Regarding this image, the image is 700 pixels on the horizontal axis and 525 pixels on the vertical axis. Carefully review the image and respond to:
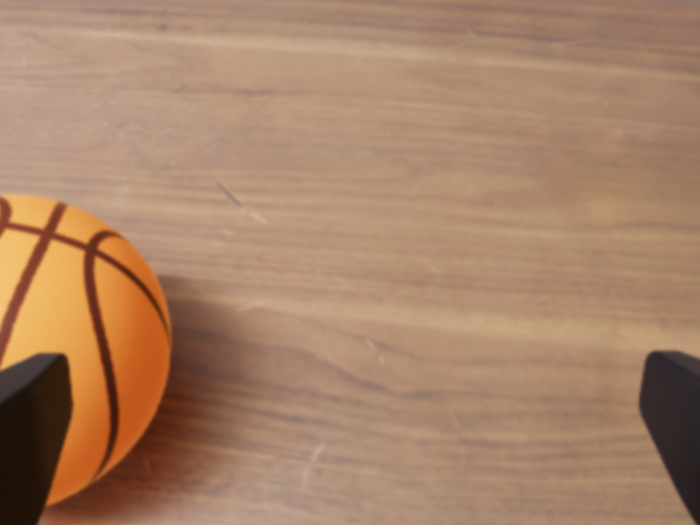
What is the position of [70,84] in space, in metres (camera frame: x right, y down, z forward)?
(-0.166, -0.105, 0.417)

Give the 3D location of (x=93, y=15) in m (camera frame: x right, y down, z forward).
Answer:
(-0.164, -0.158, 0.449)

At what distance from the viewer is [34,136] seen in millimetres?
397

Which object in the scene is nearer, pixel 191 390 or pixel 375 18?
pixel 191 390

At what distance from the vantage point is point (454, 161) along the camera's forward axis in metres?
0.397

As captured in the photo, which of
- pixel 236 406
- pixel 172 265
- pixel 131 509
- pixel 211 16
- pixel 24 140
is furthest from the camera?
pixel 211 16

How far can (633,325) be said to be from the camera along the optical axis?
13.81 inches

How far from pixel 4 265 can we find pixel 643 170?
1.051 ft

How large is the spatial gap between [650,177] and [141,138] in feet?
0.904

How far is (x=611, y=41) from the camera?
1.468 ft

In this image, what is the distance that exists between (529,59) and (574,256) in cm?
13.6

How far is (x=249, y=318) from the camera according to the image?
0.345m

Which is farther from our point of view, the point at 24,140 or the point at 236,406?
the point at 24,140

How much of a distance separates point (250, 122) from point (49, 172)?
11.4 centimetres

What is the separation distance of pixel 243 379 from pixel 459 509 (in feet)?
0.349

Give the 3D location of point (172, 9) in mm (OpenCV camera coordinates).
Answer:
(-114, -162, 453)

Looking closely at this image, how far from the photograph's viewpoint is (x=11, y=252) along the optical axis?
0.229 m

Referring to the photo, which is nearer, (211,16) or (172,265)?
(172,265)

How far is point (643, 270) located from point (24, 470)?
1.088 ft

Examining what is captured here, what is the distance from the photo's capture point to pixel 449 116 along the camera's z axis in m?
0.413

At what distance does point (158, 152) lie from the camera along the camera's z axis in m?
0.394

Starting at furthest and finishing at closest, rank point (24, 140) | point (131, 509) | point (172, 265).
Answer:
point (24, 140)
point (172, 265)
point (131, 509)

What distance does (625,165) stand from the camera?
1.310ft
